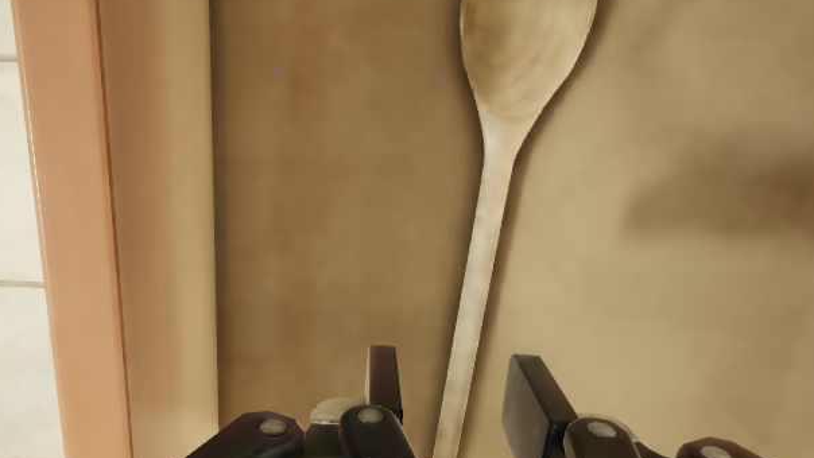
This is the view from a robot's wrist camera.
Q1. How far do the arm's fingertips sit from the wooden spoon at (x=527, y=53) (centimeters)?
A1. 17.0

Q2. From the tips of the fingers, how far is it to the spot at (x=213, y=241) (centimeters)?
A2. 16.6

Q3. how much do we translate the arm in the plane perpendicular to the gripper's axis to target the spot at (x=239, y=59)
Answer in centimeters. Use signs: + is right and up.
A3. [-7.4, +7.8]

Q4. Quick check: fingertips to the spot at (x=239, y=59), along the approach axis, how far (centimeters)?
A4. 14.5

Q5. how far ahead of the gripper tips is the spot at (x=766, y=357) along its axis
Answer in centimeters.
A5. 15.6

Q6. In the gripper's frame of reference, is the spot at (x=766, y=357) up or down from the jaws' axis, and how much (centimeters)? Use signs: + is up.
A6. -6.0

